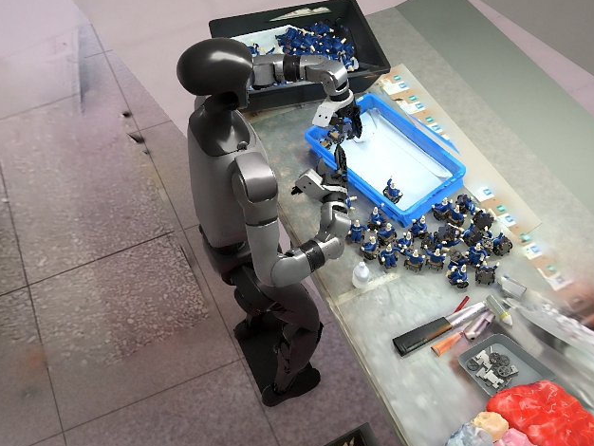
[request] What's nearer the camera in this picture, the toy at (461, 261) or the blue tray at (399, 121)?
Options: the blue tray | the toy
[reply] the toy
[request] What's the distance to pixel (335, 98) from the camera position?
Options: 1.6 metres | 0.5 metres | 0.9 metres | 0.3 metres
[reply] 1.6 metres
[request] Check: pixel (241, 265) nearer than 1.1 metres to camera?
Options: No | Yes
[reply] No
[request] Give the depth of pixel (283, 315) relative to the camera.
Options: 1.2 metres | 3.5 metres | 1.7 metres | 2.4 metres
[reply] 1.7 metres
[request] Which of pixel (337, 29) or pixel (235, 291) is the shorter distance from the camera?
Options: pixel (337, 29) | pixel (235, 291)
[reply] pixel (235, 291)
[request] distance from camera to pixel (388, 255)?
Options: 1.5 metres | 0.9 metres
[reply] 1.5 metres
